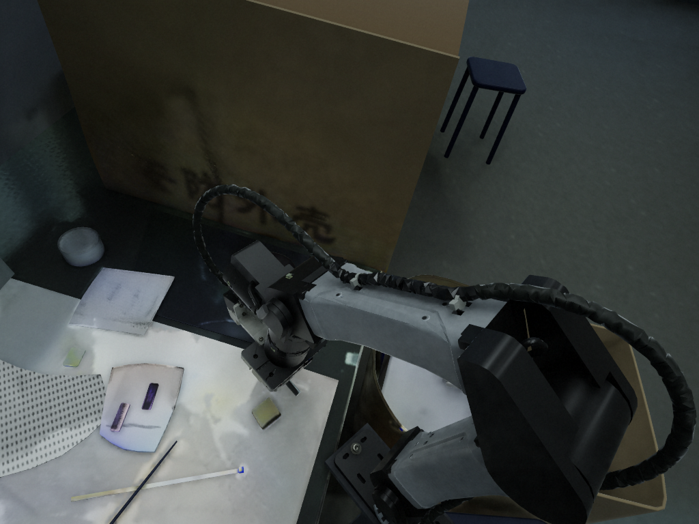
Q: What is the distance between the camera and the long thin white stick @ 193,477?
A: 568 mm
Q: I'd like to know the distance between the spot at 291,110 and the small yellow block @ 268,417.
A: 456 mm
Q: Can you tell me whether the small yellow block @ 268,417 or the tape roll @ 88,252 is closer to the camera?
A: The small yellow block
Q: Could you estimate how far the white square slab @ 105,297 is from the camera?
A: 711 mm
